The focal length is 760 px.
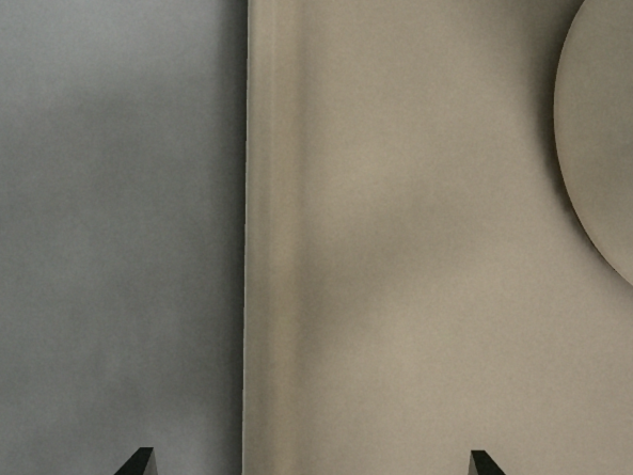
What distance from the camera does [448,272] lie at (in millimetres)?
127

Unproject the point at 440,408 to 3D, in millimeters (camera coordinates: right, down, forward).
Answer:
(21, 28, 126)

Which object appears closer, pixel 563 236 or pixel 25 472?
pixel 25 472

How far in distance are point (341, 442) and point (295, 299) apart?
0.024 m

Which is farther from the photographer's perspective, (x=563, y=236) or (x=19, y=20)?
(x=563, y=236)

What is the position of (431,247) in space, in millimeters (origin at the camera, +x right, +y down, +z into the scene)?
(19, 2, 126)

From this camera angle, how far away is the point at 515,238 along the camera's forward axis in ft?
0.433

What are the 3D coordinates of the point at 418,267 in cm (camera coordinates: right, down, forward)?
(1.7, 0.5, 12.6)

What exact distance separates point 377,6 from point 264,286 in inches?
2.03

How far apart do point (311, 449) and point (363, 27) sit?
2.70 inches

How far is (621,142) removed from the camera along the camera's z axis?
115 millimetres

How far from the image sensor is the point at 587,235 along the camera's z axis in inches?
5.31

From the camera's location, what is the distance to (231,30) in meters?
0.119

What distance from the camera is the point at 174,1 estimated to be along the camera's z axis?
11.6 centimetres

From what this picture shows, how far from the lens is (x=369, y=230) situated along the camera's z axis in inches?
4.84

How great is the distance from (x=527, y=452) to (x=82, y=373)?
76mm

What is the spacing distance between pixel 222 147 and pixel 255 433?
4.4 cm

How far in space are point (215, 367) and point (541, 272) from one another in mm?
60

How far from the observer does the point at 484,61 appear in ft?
0.430

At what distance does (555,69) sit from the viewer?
0.134 m

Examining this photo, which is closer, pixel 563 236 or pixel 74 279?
pixel 74 279
